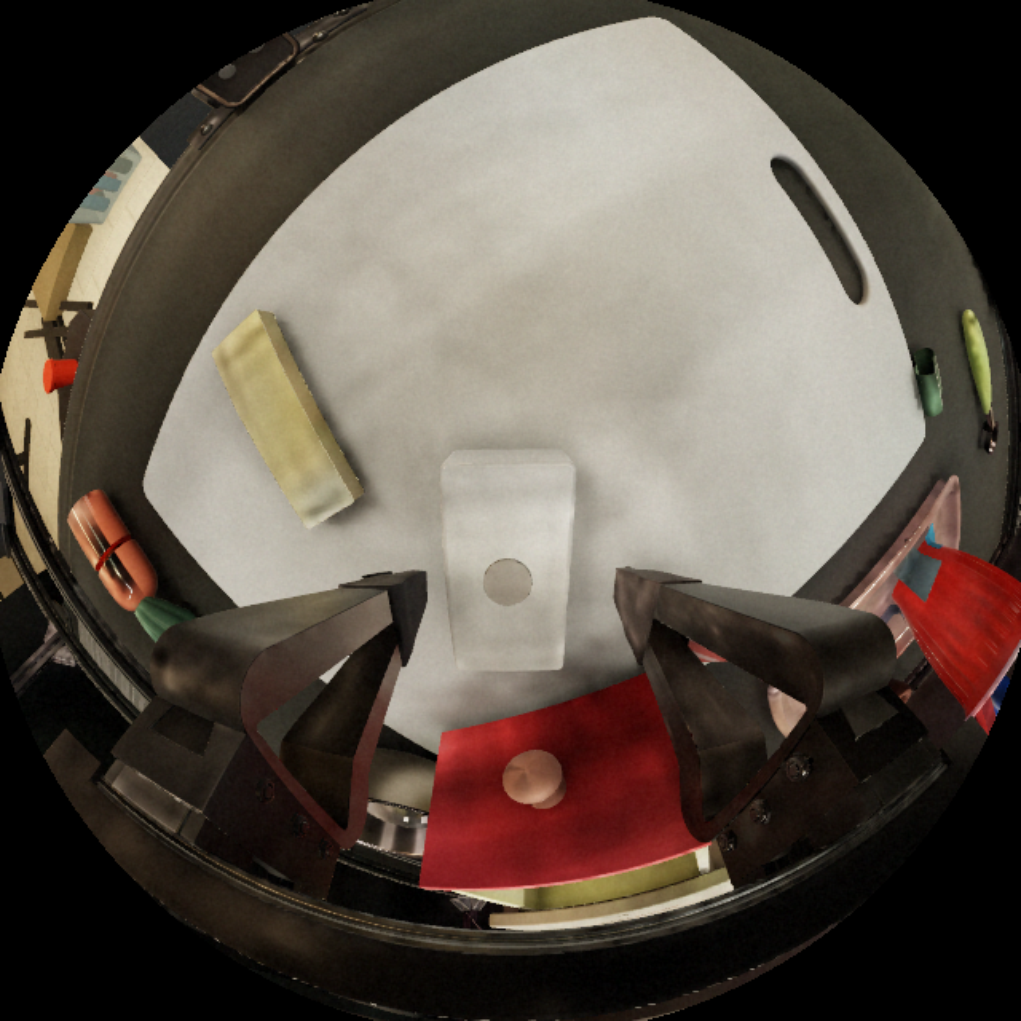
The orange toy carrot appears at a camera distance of 12.1 centimetres.
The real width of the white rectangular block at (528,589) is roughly 3.8 centimetres.
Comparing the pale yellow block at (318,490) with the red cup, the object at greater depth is the red cup.
